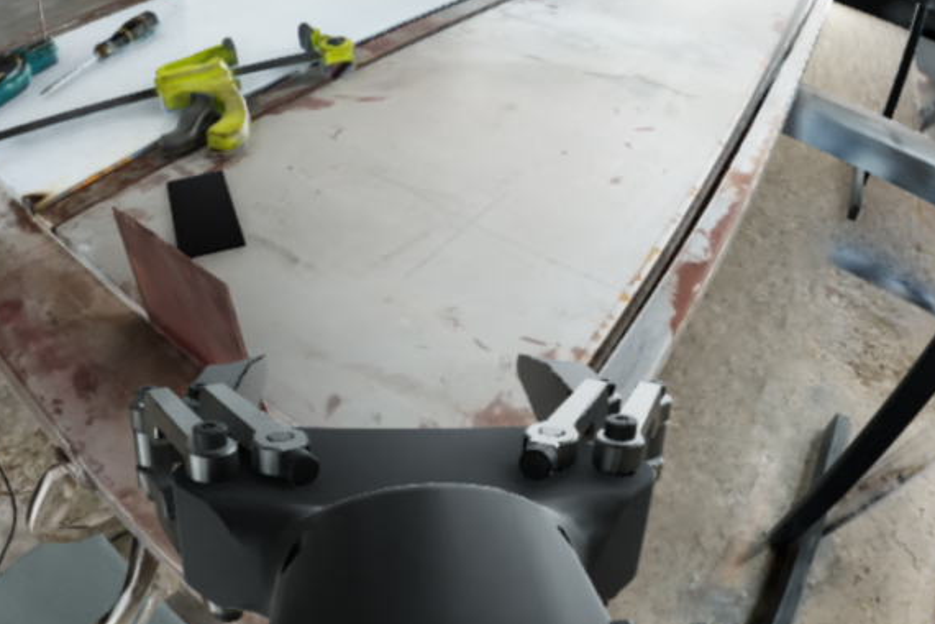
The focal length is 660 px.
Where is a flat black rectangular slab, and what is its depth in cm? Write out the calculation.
Position in the image: (210, 214)
Opposite edges: (172, 221), (234, 207)
Apparent size = sqrt((234 - 172)**2 + (221 - 207)**2) = 64 px
Physical size ~ 5.2 cm
Depth = focal length * physical size / apparent size = 660 * 5.2 / 64 = 53.6 cm
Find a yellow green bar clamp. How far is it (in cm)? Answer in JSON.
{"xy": [196, 82], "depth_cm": 65.6}
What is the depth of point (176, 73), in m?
0.668
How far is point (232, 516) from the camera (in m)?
0.101
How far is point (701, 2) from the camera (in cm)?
103.7
